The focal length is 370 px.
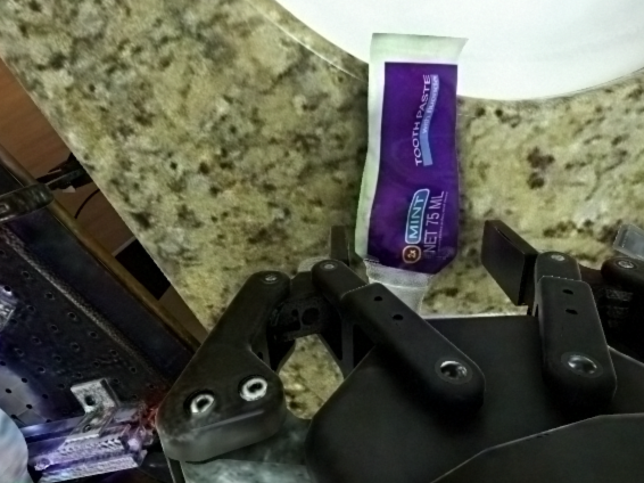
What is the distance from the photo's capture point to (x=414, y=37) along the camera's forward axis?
13.3cm

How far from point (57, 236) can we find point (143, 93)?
0.23m

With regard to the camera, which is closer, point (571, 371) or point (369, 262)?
point (571, 371)

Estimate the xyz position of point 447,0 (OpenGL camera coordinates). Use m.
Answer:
(0.088, 0.168, -0.240)

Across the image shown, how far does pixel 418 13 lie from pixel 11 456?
482mm

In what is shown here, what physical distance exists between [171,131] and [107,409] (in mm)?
344

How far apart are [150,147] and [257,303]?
0.12 m

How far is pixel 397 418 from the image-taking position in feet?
0.23

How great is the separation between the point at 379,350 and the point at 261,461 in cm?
3.3

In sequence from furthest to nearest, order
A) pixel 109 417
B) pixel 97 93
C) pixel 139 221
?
pixel 109 417, pixel 139 221, pixel 97 93

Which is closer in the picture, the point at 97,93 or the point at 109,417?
the point at 97,93

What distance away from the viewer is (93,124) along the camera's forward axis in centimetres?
17.7

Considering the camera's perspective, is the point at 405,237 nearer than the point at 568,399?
No

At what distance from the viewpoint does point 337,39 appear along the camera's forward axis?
0.20 metres

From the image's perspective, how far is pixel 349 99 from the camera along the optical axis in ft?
0.54

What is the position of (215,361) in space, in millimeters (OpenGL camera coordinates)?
(-23, -26, -84)

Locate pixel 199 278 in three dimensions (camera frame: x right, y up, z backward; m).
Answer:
(-0.068, -0.020, -0.212)

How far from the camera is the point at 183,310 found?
1.27m

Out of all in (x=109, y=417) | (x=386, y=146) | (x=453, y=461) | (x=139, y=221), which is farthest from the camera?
(x=109, y=417)

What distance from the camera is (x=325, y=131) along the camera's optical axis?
17.3 centimetres

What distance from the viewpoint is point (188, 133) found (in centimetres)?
17.7

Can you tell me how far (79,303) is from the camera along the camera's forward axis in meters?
0.36

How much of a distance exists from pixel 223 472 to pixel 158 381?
0.36 metres
